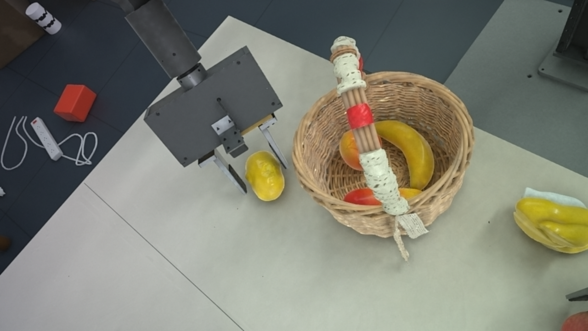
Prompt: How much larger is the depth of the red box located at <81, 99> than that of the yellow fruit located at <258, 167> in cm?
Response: 140 cm

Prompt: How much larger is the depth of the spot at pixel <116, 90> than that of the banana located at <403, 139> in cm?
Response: 149 cm

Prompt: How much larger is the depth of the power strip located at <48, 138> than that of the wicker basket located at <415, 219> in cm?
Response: 156 cm

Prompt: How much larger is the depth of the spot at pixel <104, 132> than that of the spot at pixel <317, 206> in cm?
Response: 136 cm

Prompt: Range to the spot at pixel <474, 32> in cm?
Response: 153 cm

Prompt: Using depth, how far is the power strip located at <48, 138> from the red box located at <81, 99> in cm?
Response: 26 cm

